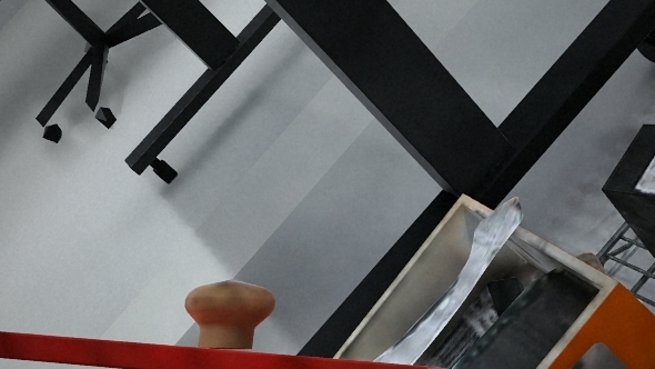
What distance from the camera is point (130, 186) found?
2.13m

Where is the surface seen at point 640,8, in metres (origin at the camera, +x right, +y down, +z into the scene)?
(0.345, -0.194, 1.044)

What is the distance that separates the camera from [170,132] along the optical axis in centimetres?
190.6

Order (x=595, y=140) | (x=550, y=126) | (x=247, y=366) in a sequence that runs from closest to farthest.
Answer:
(x=247, y=366) < (x=550, y=126) < (x=595, y=140)

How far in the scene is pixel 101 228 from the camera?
2073 millimetres

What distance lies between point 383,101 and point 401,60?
0.148 ft

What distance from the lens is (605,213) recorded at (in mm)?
1020

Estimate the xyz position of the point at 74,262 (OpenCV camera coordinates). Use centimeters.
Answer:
(-55.5, 17.2, 204.3)

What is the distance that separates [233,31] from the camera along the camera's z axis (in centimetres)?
237.3

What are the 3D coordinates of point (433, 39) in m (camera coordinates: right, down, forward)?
(0.178, -0.244, 1.581)

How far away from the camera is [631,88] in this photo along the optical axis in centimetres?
113.5

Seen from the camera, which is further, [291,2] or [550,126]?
[550,126]

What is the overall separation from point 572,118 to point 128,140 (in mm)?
1544

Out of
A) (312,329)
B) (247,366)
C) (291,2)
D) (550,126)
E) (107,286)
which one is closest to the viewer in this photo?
(247,366)

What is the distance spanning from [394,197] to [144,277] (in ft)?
2.02

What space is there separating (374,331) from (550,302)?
114 mm

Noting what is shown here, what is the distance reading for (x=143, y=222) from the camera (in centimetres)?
192.3

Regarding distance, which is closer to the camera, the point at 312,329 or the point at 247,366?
the point at 247,366

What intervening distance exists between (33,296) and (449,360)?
1727 millimetres

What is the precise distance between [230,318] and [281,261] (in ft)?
3.91

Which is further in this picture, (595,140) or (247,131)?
(247,131)

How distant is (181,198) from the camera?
187.2 cm

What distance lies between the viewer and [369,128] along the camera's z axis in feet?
5.00
